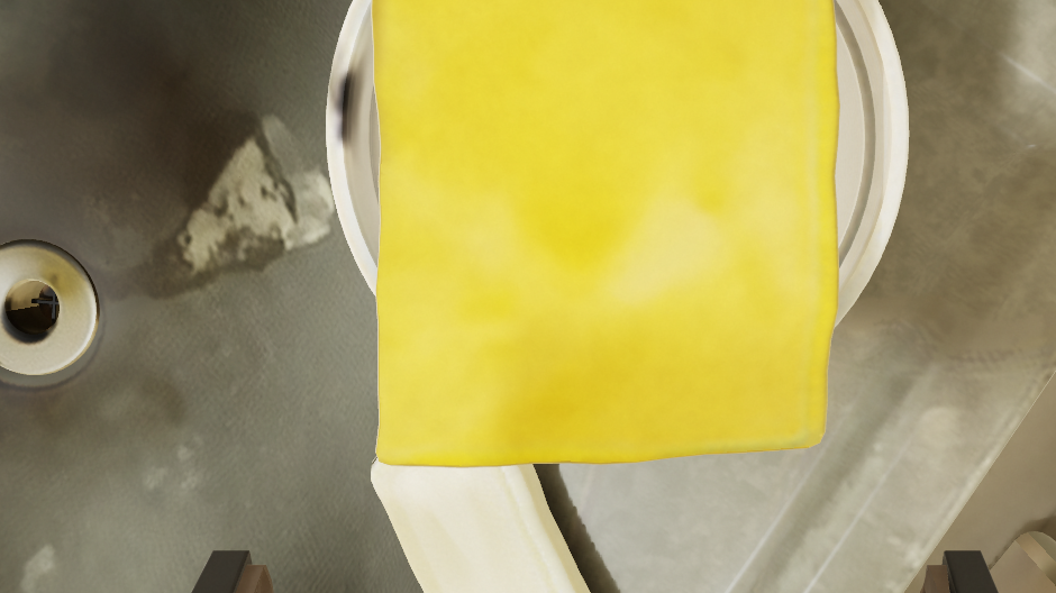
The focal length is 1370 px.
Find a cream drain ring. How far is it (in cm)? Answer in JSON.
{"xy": [29, 318], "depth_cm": 59.4}
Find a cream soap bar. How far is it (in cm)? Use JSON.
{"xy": [518, 568], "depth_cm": 34.5}
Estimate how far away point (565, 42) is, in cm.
20.9
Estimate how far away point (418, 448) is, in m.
0.218
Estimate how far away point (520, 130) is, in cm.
21.1
